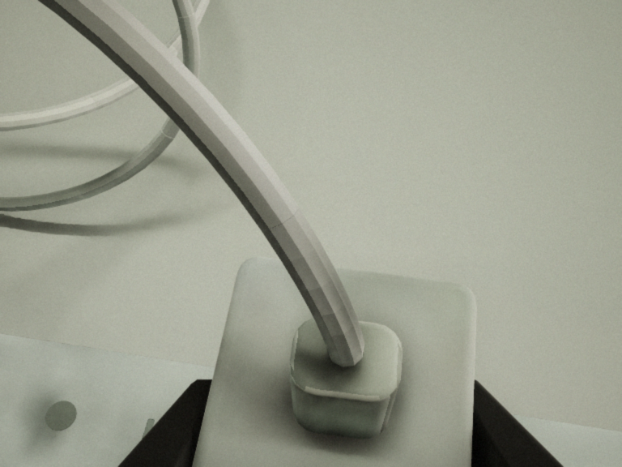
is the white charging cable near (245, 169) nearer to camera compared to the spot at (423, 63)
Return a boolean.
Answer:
true
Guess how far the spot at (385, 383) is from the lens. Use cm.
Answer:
7.6 centimeters
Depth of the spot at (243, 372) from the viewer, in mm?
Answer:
94 millimeters
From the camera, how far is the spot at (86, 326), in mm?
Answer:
183 millimeters
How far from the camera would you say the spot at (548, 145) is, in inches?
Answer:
8.5 inches
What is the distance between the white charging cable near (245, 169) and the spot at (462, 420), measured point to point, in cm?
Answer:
5.1 centimeters
